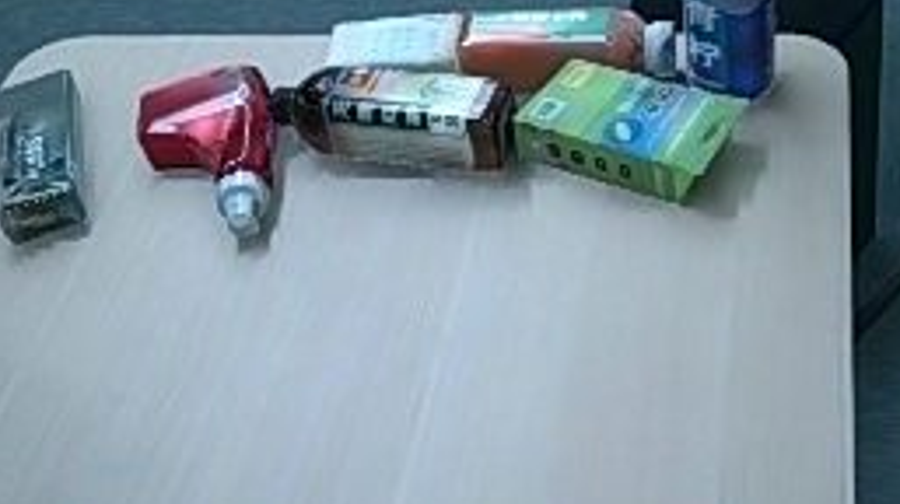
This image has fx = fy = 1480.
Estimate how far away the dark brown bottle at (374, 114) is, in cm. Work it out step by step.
Real size ≈ 16.8 cm
Edges: (291, 107), (514, 128)
Size in pixels = √((514 - 291)² + (128 - 107)²) = 224 px
Depth = focal length × real size / size in pixels = 1480 × 16.8 / 224 = 111.0 cm
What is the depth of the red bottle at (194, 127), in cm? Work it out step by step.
Real size ≈ 10.4 cm
Edges: (137, 127), (276, 127)
Size in pixels = 276 - 137 = 139 px
Depth = focal length × real size / size in pixels = 1480 × 10.4 / 139 = 110.7 cm
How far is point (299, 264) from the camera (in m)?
1.056
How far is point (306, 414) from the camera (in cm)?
95.1
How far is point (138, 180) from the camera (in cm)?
113.9
